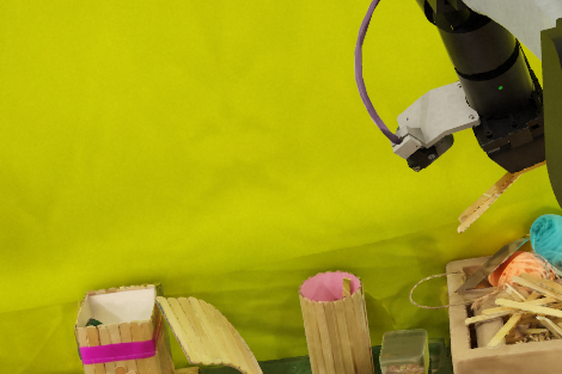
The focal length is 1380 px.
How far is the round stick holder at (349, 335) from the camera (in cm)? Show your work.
Actual size: about 6.2 cm
Edges: (306, 338), (368, 327)
Size in pixels = sqrt((368 - 306)^2 + (338 - 327)^2) = 63 px
Depth = focal length * actual size / size in pixels = 1380 * 6.2 / 63 = 135.8 cm
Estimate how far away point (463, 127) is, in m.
1.16
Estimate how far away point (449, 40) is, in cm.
109.8
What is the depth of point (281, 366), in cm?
144.8
